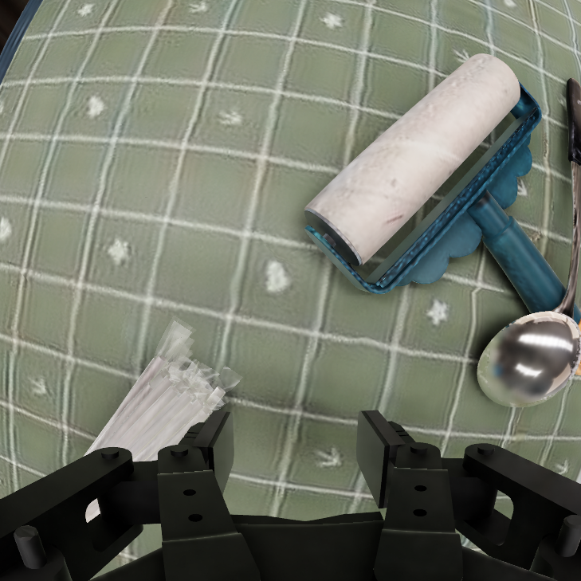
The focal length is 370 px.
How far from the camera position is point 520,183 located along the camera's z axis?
21.6 centimetres

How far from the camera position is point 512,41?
21.8 centimetres

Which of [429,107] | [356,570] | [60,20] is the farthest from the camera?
[60,20]

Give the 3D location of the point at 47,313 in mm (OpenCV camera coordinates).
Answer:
(-159, 14, 208)

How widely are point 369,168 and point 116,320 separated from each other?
169mm

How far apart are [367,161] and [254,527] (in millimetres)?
165

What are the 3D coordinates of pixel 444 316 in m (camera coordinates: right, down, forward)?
(0.094, 0.016, 0.214)

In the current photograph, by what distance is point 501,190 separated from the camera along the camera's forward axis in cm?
19.6

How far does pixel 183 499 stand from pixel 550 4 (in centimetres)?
44.5

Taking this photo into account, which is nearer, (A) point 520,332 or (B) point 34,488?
(B) point 34,488

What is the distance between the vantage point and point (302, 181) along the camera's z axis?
213mm

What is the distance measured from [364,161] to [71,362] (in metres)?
0.21

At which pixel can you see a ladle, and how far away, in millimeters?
(554,336), 170 millimeters

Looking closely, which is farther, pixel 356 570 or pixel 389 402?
pixel 389 402

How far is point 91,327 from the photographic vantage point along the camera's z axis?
0.21m

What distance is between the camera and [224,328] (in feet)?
0.70

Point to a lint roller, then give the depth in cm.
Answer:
[382, 173], 17.1 cm

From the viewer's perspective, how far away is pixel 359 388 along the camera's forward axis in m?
0.21

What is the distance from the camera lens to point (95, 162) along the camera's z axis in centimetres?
21.1
